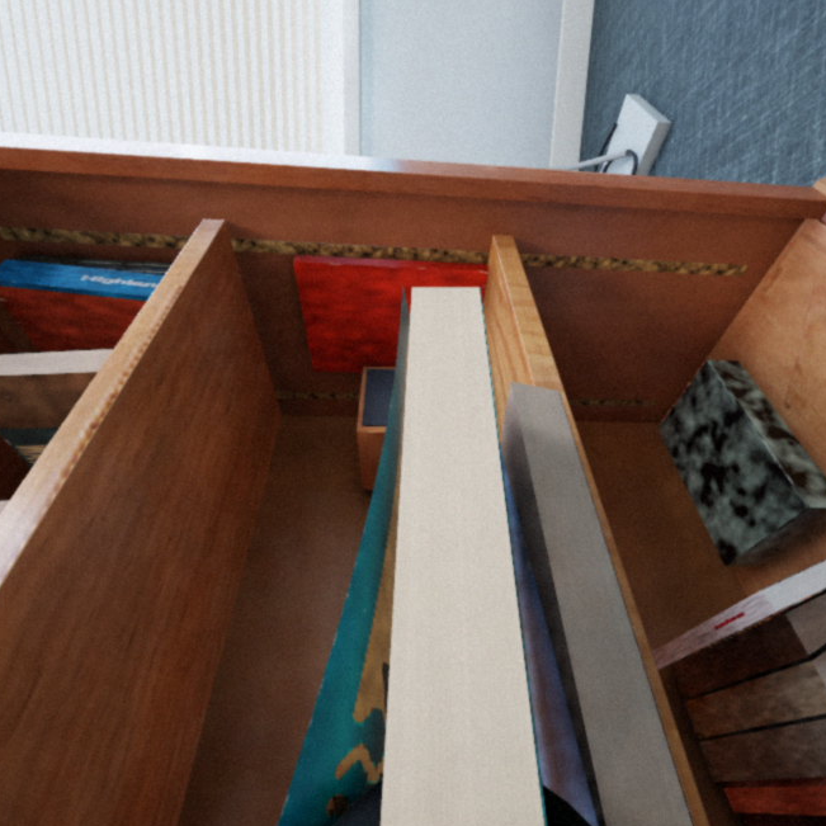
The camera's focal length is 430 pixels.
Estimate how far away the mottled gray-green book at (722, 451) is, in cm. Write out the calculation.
True span ≈ 22.4 cm
Edge pixels: (681, 396), (792, 544)
Span in the image = √((792 − 681)² + (544 − 396)²) = 185 px
Depth = focal length × true span ÷ span in the image = 430 × 22.4 ÷ 185 = 52.1 cm
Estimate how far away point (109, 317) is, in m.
0.45
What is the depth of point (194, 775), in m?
0.40
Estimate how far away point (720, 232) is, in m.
0.49
